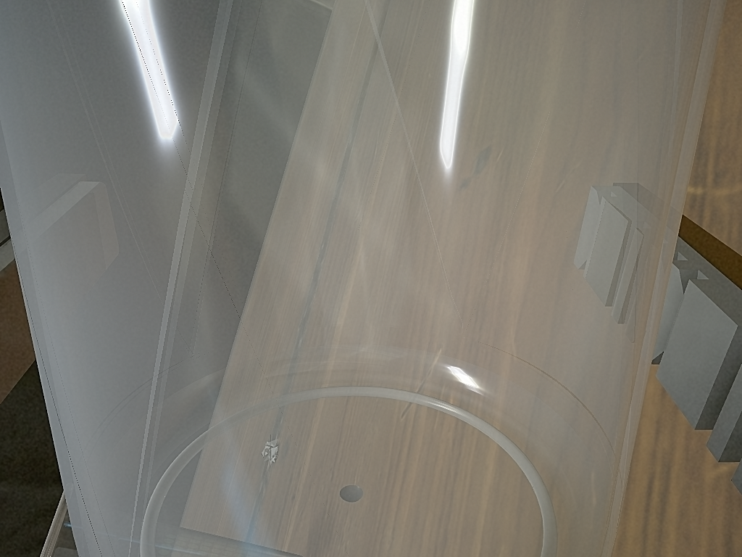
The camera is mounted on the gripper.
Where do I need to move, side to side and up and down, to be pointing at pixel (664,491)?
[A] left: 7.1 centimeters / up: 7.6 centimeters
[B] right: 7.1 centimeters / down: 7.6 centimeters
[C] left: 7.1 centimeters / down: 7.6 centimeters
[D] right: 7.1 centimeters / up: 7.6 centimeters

[B]

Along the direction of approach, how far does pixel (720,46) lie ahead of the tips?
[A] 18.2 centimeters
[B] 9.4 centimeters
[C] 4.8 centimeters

[B]

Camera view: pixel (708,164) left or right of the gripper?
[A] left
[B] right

[B]

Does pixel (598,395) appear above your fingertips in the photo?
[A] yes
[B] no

[B]

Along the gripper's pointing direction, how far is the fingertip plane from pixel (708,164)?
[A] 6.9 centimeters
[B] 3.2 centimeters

[A]

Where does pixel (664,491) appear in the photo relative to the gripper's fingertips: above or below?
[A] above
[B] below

[B]

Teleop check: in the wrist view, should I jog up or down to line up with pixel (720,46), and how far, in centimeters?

Up: 1.1 centimeters

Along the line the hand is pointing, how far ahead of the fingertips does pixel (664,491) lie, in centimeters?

1.5 centimeters

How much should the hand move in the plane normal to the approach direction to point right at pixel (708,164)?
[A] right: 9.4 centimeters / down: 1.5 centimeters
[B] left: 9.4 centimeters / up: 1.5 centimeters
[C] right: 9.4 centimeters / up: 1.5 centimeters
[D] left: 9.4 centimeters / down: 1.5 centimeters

[A]

